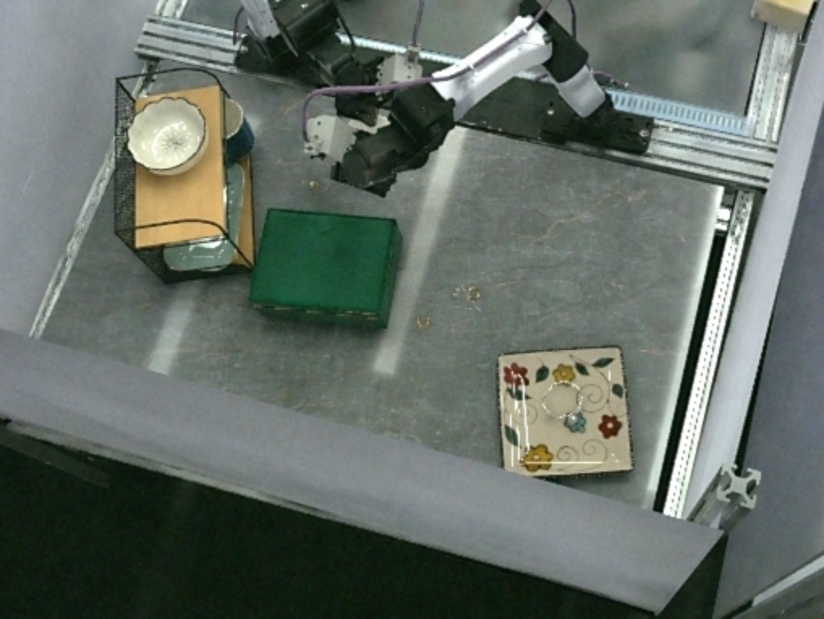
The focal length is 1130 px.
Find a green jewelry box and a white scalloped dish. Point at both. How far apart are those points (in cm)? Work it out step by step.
Green jewelry box: pixel (334, 253), depth ≈ 193.5 cm
White scalloped dish: pixel (183, 141), depth ≈ 195.4 cm
Gap in the image plane ≈ 32.5 cm
Depth gap = 195.4 - 193.5 = 1.9 cm
Total distance = √(gap in the image plane² + depth gap²) = √(32.5² + 1.9²) = 32.6 cm
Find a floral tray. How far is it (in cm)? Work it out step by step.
Location: (531, 448)
Opposite edges: (498, 417), (629, 408)
Apparent size = √((629 - 498)² + (417 - 408)²) = 131 px
Actual size ≈ 21.3 cm
Depth = focal length × actual size / apparent size = 1130 × 21.3 / 131 = 183.7 cm
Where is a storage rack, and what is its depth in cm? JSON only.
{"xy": [177, 213], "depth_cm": 191.1}
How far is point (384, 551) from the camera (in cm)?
257.4
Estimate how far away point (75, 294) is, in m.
2.06
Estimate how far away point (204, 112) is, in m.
1.98
